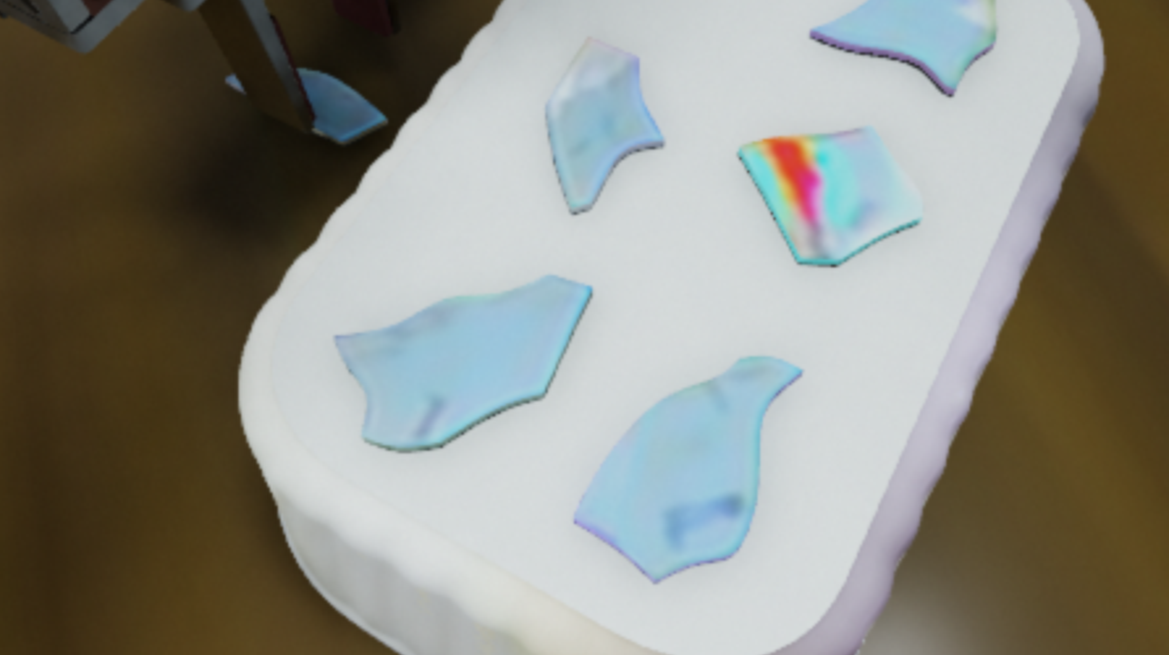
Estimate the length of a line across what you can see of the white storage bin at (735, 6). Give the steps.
Physical size: about 14.4 cm
Opposite edges: (391, 149), (956, 432)
Size in pixels = sqrt((956 - 391)^2 + (432 - 149)^2) = 632 px
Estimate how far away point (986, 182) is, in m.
0.229
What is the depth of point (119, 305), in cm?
29.2
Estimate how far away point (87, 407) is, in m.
0.278
